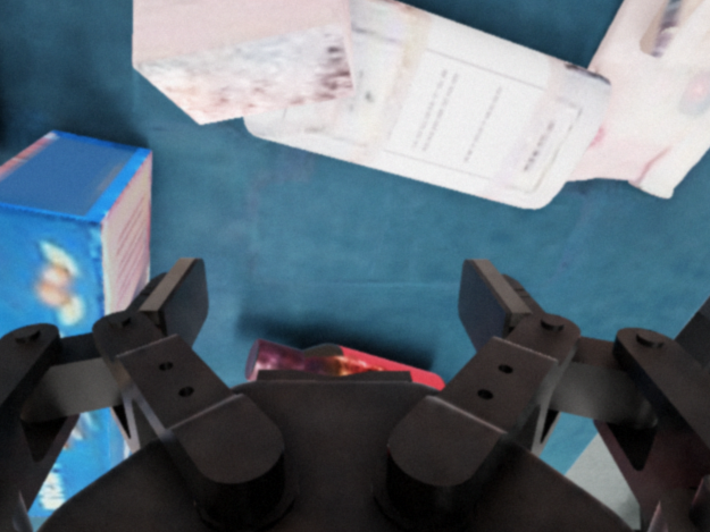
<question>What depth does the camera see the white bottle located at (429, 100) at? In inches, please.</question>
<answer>Maybe 8.5 in.</answer>
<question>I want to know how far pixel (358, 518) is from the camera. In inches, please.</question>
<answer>It's roughly 2.4 in from the lens.</answer>
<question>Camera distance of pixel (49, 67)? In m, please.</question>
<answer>It's about 0.209 m away.</answer>
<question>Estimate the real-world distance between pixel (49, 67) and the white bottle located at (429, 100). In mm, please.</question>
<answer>That's roughly 191 mm.</answer>
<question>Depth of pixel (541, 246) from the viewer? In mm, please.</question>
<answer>About 324 mm.</answer>
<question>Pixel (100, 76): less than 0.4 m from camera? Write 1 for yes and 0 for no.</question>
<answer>1</answer>
